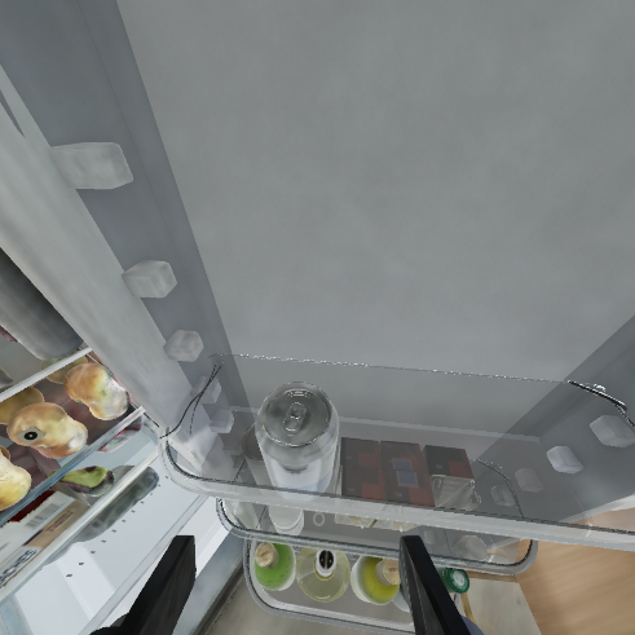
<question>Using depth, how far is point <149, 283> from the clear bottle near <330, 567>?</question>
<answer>approx 405 mm</answer>
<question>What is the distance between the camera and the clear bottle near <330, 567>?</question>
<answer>Approximately 301 mm.</answer>
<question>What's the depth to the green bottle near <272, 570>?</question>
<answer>It's 346 mm away.</answer>
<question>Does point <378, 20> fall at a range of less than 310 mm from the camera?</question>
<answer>yes</answer>
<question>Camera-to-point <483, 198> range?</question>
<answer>I'd say 166 mm.</answer>
